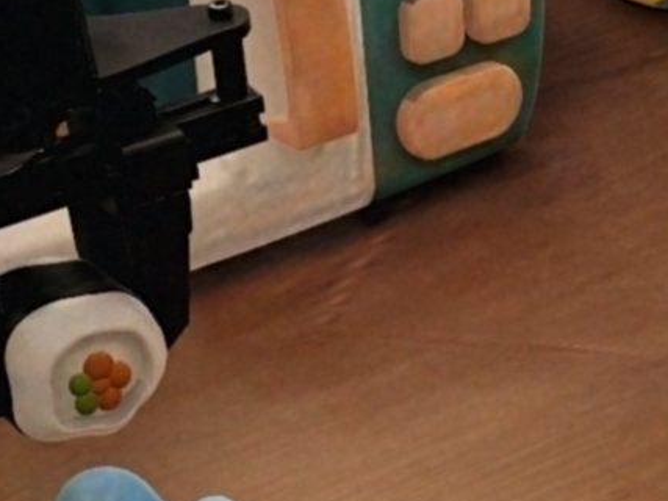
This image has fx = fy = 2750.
Question: Find which of pixel [487, 318] and pixel [149, 365] lies farther from the camera. Use a full sentence.
Answer: Ranking pixel [487, 318] and pixel [149, 365] by depth, the farther comes out as pixel [487, 318].

Question: Find which of pixel [452, 237] and pixel [154, 262] lies farther from the camera. Use a full sentence.
Answer: Ranking pixel [452, 237] and pixel [154, 262] by depth, the farther comes out as pixel [452, 237].

Question: Find which of pixel [113, 412] and pixel [343, 194] lies farther from the camera. Use a full sentence.
Answer: Ranking pixel [113, 412] and pixel [343, 194] by depth, the farther comes out as pixel [343, 194].

Question: Estimate how far from the lens pixel [299, 30] is. A rough figure will do. Use a full sentence.
Answer: From where the picture was taken, pixel [299, 30] is about 25 in away.

Question: What's the straight distance from pixel [343, 194] over to pixel [149, 365]? A rough figure will do. Use a full sentence.
Answer: The 3D distance between pixel [343, 194] and pixel [149, 365] comes to 6 in.

